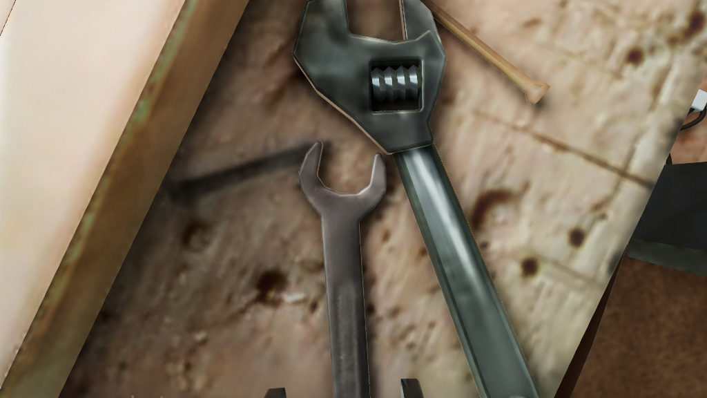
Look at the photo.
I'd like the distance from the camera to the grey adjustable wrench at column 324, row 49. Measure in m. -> 0.163 m
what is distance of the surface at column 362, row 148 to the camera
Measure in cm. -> 17.6 cm
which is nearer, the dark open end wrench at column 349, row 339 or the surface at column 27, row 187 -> the surface at column 27, row 187
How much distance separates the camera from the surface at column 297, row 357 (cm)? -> 17.8 cm
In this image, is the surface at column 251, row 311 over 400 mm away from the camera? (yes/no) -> no
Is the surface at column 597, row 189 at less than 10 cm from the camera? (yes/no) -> no
